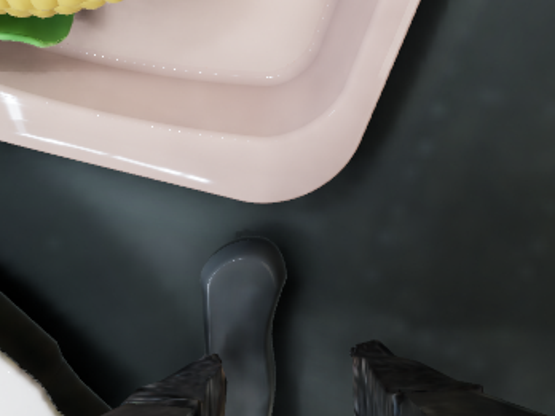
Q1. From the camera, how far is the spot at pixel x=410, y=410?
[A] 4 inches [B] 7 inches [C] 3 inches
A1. [A] 4 inches

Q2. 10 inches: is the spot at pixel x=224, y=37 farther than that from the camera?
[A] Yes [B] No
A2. [B] No

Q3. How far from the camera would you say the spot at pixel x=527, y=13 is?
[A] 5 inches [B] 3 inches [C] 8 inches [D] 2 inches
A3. [A] 5 inches

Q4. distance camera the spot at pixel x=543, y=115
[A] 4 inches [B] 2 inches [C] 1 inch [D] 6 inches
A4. [D] 6 inches

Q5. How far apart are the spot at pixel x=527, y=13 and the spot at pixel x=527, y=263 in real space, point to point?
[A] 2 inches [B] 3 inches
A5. [A] 2 inches

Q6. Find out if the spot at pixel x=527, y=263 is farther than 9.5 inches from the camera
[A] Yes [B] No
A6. [B] No

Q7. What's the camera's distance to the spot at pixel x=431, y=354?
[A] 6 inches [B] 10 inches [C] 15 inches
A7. [A] 6 inches

